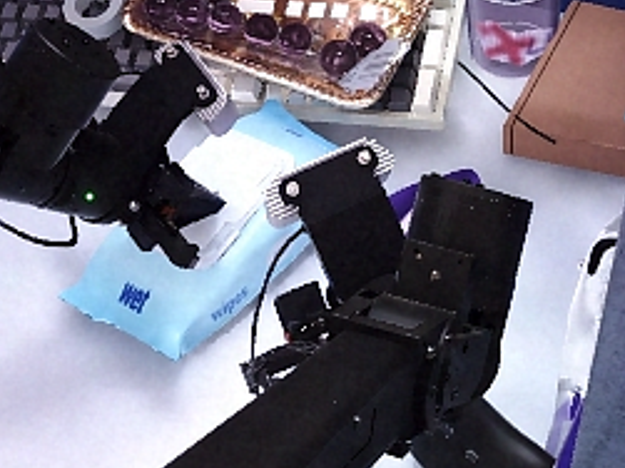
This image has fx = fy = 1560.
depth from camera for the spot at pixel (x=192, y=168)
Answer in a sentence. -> Seen from the camera, the spot at pixel (x=192, y=168) lies at a depth of 116.5 centimetres.
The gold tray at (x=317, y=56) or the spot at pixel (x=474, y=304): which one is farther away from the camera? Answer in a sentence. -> Between the gold tray at (x=317, y=56) and the spot at pixel (x=474, y=304), the greater distance from the camera belongs to the gold tray at (x=317, y=56).
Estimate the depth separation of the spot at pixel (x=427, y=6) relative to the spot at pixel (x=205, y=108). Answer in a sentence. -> In this image, the spot at pixel (x=427, y=6) is behind the spot at pixel (x=205, y=108) by roughly 20.8 centimetres.
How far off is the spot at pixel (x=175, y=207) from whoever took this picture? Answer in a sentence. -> From the lens, the spot at pixel (x=175, y=207) is about 105.3 centimetres away.
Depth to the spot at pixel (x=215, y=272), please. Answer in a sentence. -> From the lens, the spot at pixel (x=215, y=272) is about 110.9 centimetres away.
